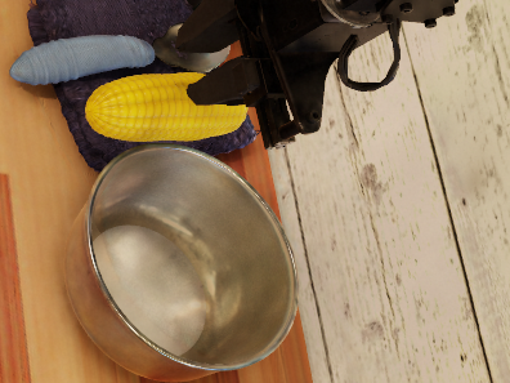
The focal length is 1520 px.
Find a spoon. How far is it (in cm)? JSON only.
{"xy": [71, 52], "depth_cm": 76.5}
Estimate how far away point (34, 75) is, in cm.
75.5
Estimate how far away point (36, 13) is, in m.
0.784
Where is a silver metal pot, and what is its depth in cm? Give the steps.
Location: (196, 244)
Edge pixels: (77, 215), (291, 326)
Size in pixels = √((291 - 77)² + (326 - 215)²) = 241 px
Actual size ≈ 11.7 cm
Distance = focal length · actual size / size in pixels = 1520 · 11.7 / 241 = 73.8 cm
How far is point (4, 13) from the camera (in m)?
0.777
